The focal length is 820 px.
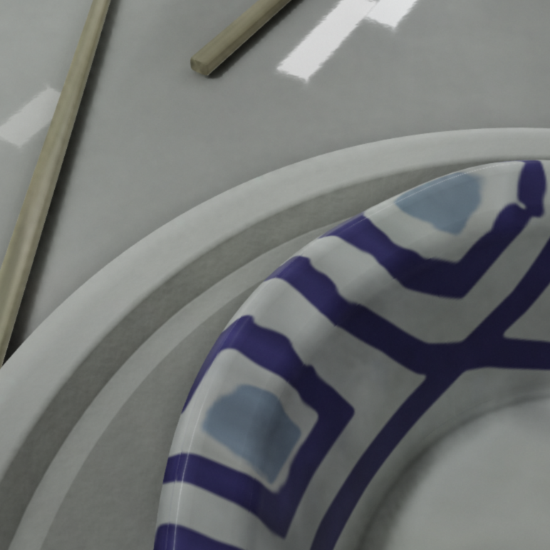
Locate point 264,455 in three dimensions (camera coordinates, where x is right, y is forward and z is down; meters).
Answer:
(-0.001, 0.114, 0.025)

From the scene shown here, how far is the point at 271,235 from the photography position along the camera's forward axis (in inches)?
6.36

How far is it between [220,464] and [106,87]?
14.0cm

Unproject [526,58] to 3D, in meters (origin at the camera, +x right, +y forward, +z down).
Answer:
(0.070, 0.231, -0.061)

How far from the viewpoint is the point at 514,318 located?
0.480ft

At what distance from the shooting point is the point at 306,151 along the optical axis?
0.674ft

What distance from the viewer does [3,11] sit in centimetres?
24.2

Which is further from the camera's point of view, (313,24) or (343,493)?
(313,24)

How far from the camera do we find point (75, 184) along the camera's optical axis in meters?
0.197

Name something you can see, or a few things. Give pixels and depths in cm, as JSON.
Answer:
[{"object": "wooden chopstick", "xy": [11, 284], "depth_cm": 17.1}]

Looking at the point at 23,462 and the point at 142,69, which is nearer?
the point at 23,462

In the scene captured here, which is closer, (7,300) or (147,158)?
(7,300)

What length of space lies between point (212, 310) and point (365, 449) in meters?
0.039

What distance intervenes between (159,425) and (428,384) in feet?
0.155

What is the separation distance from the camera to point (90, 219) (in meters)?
0.189

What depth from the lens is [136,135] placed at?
0.208 metres

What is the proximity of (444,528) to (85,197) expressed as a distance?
10.9 centimetres

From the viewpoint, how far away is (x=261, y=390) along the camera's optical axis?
118 mm
